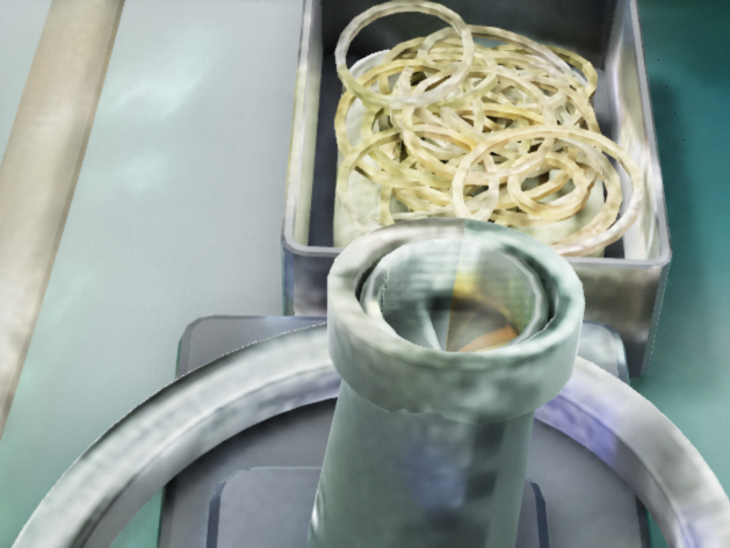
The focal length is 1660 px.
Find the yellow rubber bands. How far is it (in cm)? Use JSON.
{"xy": [454, 139], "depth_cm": 27.2}
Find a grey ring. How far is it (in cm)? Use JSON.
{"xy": [178, 435], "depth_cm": 22.2}
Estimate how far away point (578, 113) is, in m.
0.288
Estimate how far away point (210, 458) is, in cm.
22.9
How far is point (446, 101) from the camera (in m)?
0.278
